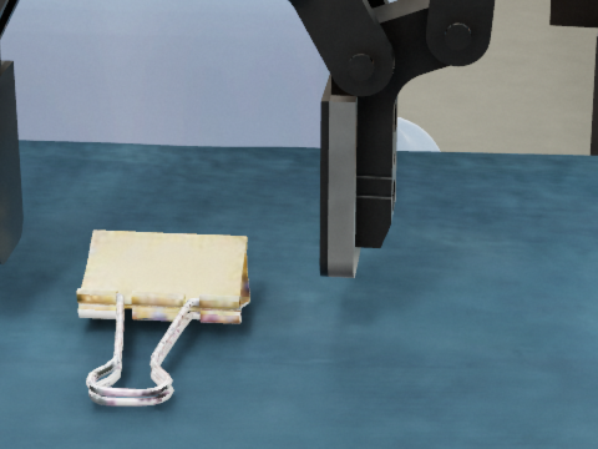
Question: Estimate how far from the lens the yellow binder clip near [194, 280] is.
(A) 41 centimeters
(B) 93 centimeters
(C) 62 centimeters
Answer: A

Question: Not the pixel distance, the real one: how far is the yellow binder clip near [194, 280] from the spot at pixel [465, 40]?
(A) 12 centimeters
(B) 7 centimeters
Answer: B

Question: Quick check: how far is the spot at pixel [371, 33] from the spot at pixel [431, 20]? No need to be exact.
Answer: 1 centimeter

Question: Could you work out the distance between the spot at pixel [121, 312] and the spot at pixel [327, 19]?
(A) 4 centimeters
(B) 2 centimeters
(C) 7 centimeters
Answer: C

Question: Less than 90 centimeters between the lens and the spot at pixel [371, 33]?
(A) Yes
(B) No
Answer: A

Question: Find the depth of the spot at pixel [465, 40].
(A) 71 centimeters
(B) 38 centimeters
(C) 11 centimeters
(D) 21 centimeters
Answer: B

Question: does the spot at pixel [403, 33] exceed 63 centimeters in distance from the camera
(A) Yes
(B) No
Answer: B

